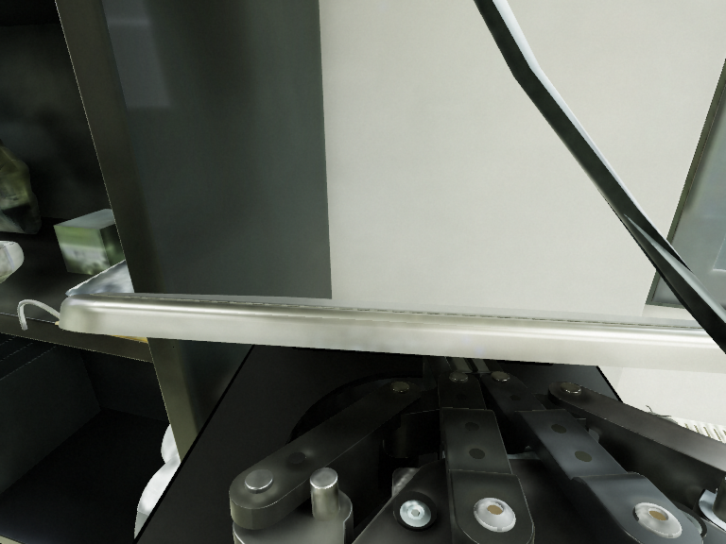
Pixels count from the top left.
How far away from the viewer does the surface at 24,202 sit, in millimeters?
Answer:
I'd estimate 541 mm.
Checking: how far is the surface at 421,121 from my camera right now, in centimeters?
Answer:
The surface at 421,121 sits about 48.1 cm away.
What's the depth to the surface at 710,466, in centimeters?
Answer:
Looks like 8.9 cm.
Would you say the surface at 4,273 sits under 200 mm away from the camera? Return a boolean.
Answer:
False
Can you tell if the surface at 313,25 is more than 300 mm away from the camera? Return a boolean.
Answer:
True
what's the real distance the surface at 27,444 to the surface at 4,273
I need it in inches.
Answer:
The distance is about 20.6 in.
